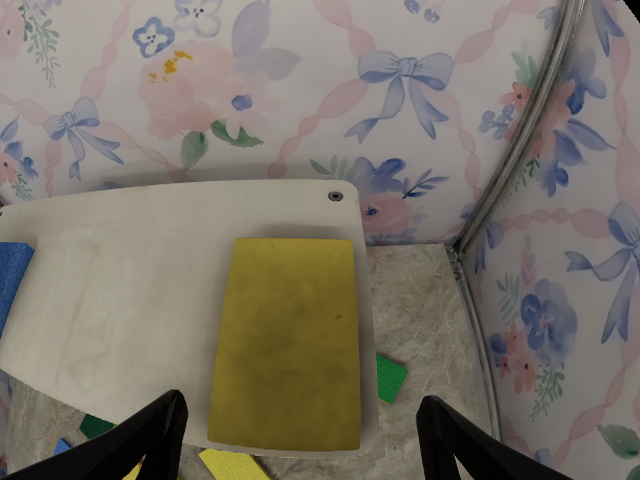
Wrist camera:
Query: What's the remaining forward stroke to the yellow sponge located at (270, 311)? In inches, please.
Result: Something like 2.2 in.
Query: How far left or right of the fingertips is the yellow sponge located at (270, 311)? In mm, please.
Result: Estimate: 17 mm left.
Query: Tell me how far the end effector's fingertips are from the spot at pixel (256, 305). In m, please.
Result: roughly 0.065 m
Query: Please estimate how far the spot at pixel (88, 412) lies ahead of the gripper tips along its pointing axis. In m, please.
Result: 0.014 m from the fingertips.
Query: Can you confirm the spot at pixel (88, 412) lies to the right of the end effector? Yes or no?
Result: no
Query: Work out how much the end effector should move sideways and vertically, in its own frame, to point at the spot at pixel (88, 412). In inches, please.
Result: It's 5.3 in left and 2.0 in down.
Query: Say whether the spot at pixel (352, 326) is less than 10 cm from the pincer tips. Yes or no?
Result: yes
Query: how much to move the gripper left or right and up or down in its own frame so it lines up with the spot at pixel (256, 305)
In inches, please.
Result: Shift 0.9 in left and 0.4 in up.
